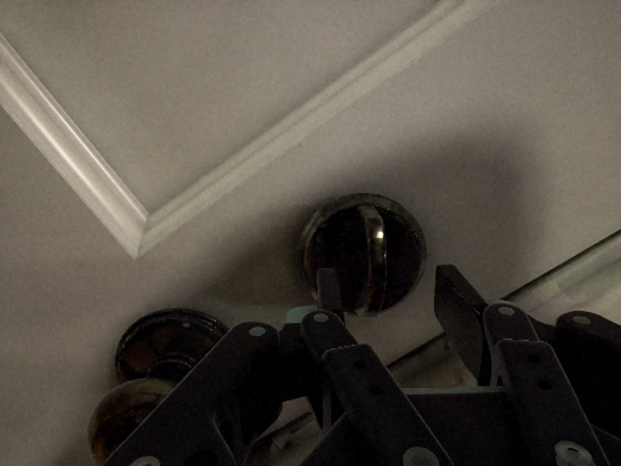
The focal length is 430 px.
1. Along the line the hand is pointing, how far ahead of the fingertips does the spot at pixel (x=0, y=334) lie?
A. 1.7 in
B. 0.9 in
A
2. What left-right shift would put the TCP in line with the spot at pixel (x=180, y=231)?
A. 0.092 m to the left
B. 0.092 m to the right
A
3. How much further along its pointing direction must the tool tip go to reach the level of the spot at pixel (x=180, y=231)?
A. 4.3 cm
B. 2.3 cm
A
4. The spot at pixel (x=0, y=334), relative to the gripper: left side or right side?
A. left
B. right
A
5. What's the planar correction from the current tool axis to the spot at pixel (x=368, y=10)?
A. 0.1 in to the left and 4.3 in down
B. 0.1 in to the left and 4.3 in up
B
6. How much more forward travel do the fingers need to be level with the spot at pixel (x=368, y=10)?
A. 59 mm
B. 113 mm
A
